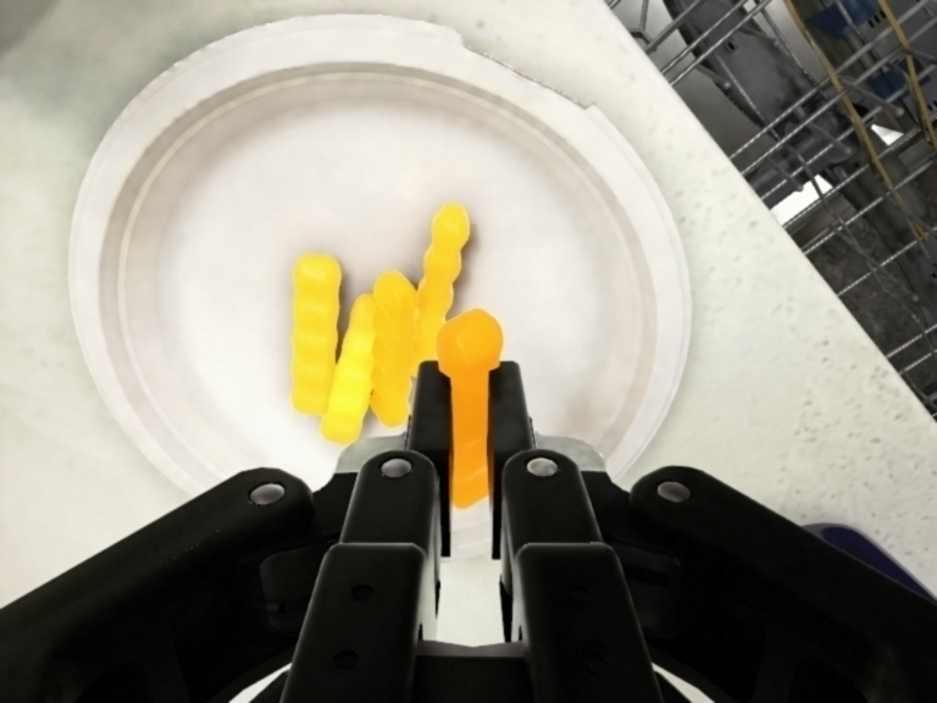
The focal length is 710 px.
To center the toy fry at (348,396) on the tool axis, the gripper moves 38 mm left and 32 mm down.
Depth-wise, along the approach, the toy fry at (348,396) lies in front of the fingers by 61 mm.
